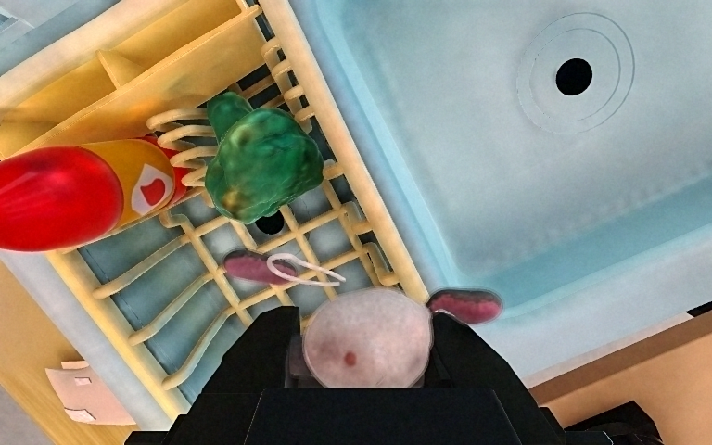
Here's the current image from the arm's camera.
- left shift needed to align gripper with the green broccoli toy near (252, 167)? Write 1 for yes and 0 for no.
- 1
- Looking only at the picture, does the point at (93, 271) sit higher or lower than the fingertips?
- In the picture, the point at (93, 271) appears higher than the fingertips.
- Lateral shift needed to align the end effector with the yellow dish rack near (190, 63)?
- Probably 6.3 centimeters left.
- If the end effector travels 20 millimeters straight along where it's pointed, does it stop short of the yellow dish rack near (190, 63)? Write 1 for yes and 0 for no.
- 1
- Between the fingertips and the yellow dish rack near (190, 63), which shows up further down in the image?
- In the image, the fingertips appear further down.
